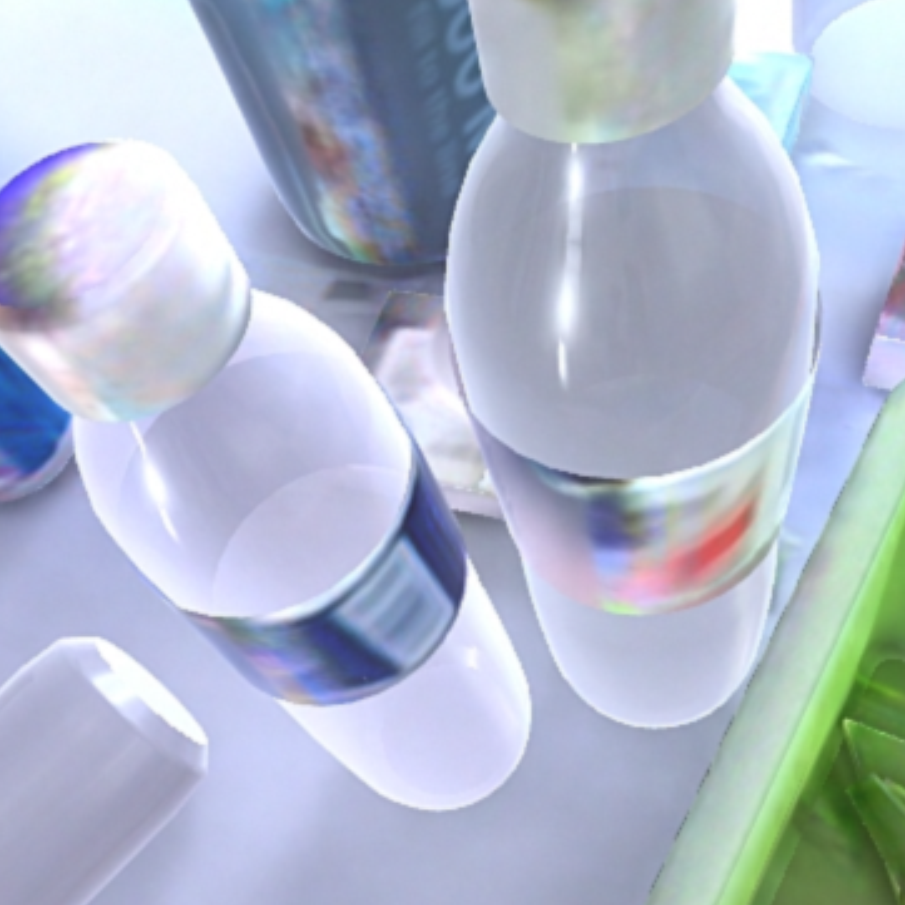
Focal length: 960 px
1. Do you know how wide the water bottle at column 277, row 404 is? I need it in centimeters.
5.2 cm.
